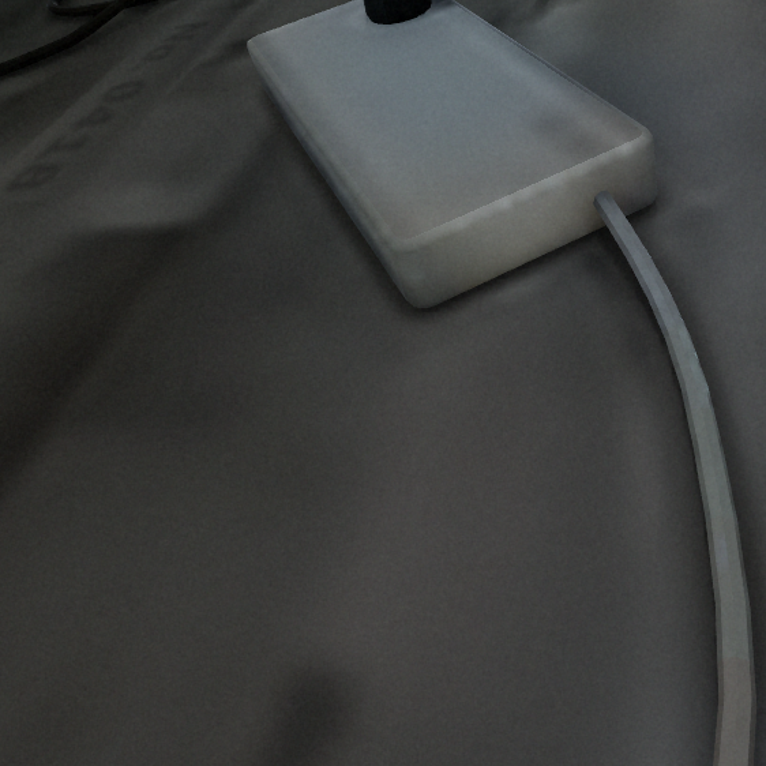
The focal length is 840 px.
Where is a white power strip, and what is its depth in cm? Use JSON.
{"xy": [420, 162], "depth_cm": 32.0}
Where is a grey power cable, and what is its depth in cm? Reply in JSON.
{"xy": [660, 297], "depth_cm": 27.0}
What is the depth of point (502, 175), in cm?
30.3
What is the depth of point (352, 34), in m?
0.43
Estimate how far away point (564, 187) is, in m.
0.30
